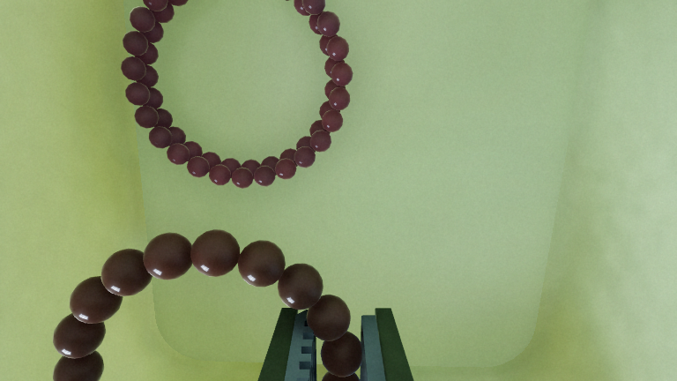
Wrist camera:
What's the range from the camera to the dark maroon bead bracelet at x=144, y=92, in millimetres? 104
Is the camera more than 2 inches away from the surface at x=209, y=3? Yep.
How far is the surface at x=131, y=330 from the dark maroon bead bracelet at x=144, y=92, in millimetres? 75
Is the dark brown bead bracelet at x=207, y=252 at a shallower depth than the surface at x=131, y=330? Yep.
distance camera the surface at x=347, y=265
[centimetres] 12.8
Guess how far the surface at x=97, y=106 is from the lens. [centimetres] 10.8
